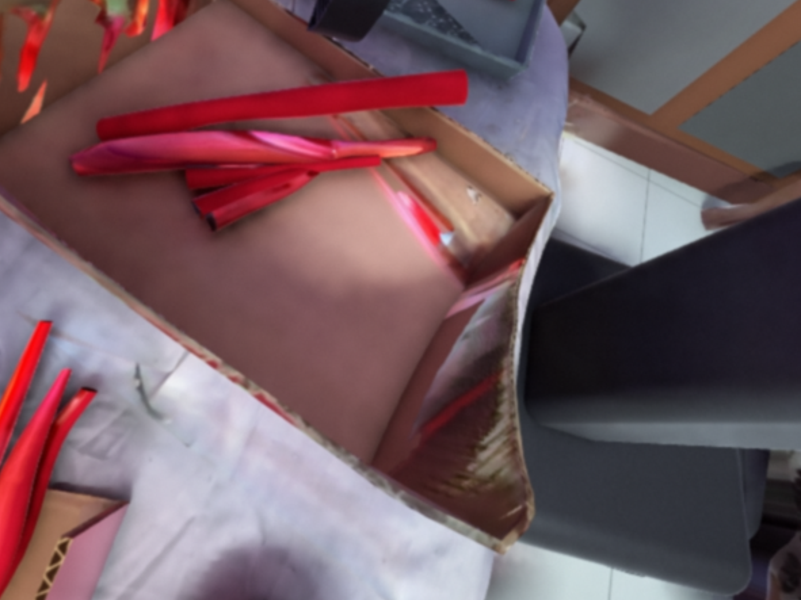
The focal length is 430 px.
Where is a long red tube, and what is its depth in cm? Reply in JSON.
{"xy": [433, 83], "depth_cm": 31.0}
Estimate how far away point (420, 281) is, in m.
0.31
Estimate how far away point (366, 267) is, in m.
0.31
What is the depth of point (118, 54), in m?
0.31
